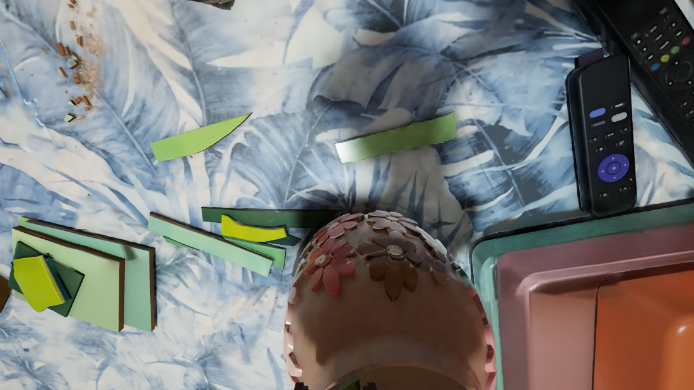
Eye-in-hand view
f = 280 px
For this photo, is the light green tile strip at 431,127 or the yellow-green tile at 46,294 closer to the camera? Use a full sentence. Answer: Looking at the light green tile strip at 431,127 and the yellow-green tile at 46,294, what sits nearer the lens is the light green tile strip.
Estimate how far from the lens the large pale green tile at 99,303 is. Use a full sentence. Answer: The large pale green tile at 99,303 is at a depth of 34.2cm.
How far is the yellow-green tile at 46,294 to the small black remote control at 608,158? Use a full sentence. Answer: The vector from the yellow-green tile at 46,294 to the small black remote control at 608,158 has a length of 60.2cm.
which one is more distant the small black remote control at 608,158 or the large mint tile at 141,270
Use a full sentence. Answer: Looking at the small black remote control at 608,158 and the large mint tile at 141,270, the one further back is the large mint tile.
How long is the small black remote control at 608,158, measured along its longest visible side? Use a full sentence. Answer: Judging from the image, the small black remote control at 608,158 is about 15.0cm long.
